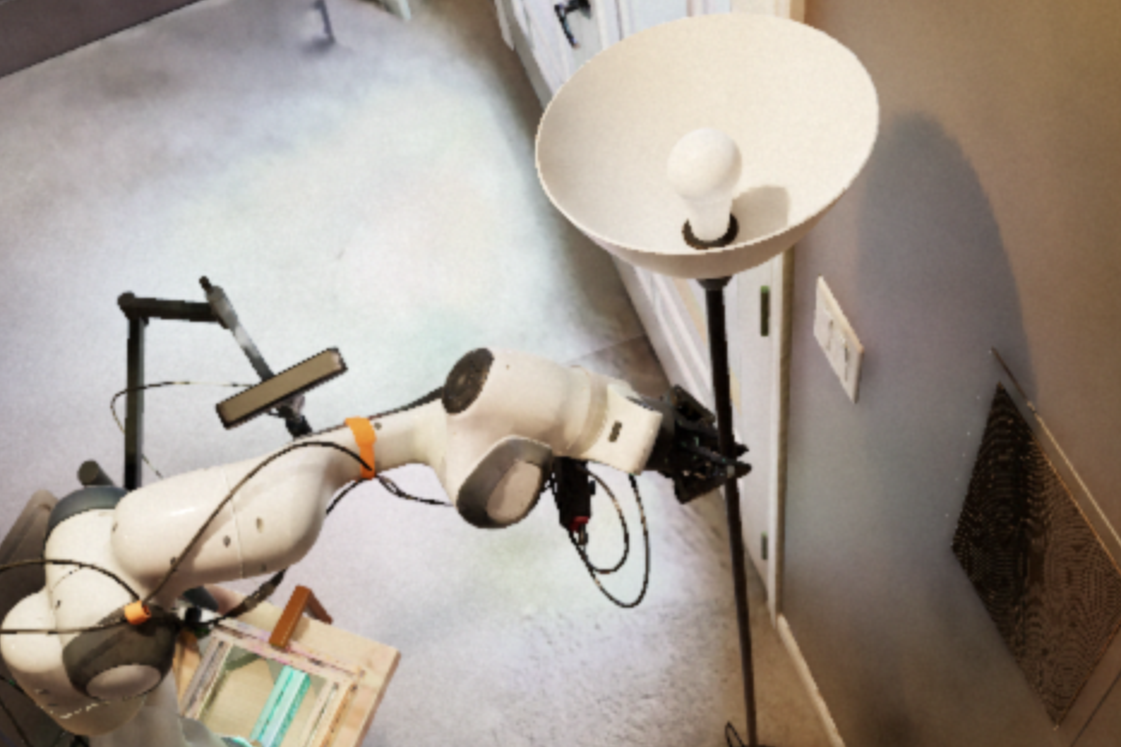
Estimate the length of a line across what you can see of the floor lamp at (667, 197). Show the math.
Real size: about 21.3 cm
Edges: (535, 139), (785, 249)
Size in pixels = sqrt((785 - 535)^2 + (249 - 139)^2) = 273 px
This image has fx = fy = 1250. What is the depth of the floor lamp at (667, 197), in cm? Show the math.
Depth = focal length * real size / size in pixels = 1250 * 21.3 / 273 = 97.5 cm
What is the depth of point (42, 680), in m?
1.247
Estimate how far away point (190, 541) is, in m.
1.127
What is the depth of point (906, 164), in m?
1.106
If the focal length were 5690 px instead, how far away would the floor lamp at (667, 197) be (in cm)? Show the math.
Depth = focal length * real size / size in pixels = 5690 * 21.3 / 273 = 443.9 cm
